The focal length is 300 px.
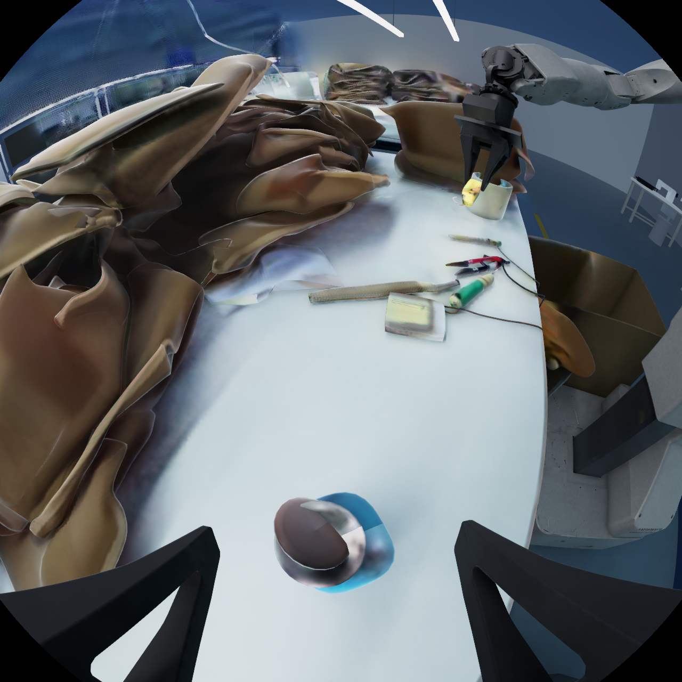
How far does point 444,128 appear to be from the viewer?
0.512 meters

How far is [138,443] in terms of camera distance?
0.710ft

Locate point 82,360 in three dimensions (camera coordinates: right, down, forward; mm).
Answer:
(-185, 14, 154)

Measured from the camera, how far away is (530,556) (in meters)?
0.042

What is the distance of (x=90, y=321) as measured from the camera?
179 millimetres

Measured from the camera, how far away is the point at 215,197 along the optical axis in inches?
14.22

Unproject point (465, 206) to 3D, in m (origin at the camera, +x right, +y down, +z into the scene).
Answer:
(0.275, -0.298, 0.566)

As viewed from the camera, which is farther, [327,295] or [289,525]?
[327,295]

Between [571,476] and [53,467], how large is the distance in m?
1.033

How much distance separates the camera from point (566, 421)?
70.2 centimetres

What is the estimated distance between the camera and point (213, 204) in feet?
1.201

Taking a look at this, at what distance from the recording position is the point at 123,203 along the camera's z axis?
23.5 cm

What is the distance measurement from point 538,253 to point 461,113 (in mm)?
643

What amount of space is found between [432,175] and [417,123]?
0.151 metres

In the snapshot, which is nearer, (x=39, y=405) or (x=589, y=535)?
(x=39, y=405)

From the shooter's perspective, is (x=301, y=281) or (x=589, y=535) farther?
(x=589, y=535)

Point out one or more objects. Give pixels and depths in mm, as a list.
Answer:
- small block (412, 309): 328 mm
- blue bottle (348, 552): 96 mm

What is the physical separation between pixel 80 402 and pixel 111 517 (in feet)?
0.297
